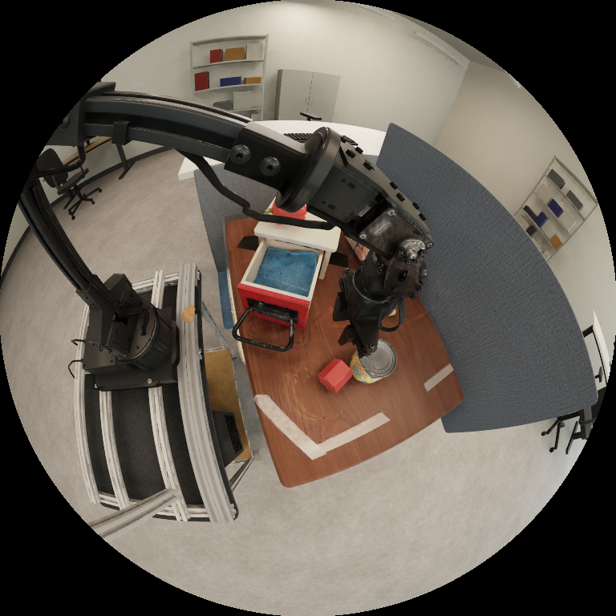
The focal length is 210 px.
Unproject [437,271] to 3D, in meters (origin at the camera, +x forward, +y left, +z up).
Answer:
(0.386, -0.272, 0.077)

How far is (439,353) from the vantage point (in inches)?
15.26

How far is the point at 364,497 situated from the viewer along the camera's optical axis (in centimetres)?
70.8

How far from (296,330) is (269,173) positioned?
0.32 metres

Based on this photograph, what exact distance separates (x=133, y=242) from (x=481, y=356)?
210.3cm

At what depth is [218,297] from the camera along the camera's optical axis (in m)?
1.14

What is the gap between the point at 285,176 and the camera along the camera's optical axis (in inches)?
3.16

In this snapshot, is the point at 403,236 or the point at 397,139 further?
the point at 397,139

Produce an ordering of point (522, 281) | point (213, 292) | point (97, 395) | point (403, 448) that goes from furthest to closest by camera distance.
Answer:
point (213, 292)
point (403, 448)
point (97, 395)
point (522, 281)

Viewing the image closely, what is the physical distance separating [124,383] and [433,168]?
694 millimetres

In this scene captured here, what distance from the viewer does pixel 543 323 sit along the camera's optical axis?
0.574 ft

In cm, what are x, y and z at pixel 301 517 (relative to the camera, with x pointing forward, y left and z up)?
(63.7, 2.8, -96.1)

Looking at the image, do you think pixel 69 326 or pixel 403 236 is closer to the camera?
pixel 403 236

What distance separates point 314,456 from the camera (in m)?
0.28

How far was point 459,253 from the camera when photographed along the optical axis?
1.045 ft

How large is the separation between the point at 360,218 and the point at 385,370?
26.0 centimetres

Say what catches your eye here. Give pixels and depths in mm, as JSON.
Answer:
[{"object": "drawer", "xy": [259, 304], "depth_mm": 327}, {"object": "red hexagonal block", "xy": [333, 381], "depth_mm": 304}]

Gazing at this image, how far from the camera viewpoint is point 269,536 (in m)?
0.56
